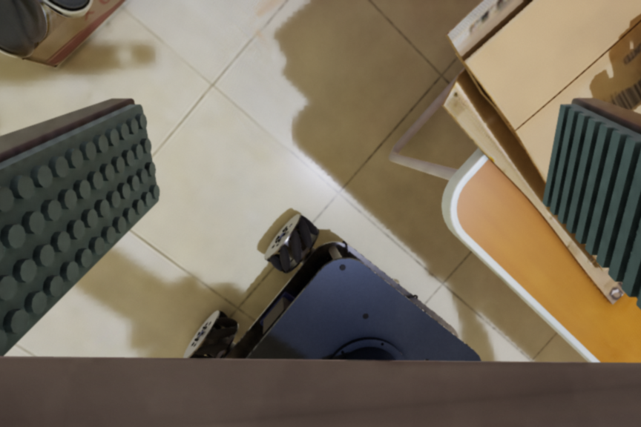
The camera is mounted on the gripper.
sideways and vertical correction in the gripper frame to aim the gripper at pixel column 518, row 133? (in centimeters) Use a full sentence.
In the gripper's own frame, pointing the fingers straight at pixel column 518, row 133 calls for a shift of 16.0cm to the right and 8.8cm down.
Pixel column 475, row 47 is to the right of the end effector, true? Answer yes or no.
yes
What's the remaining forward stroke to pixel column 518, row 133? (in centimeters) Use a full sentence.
For the fingertips to be even with pixel column 518, row 133, the arm must advance 33.9cm.
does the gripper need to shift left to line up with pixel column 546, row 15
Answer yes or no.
no
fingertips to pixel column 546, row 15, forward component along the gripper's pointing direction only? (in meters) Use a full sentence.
Pixel column 546, row 15 lies ahead of the gripper tips, along the gripper axis, by 0.370m.
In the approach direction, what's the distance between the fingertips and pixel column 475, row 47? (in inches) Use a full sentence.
The fingertips would come level with pixel column 475, row 47 after a forward move of 14.5in.
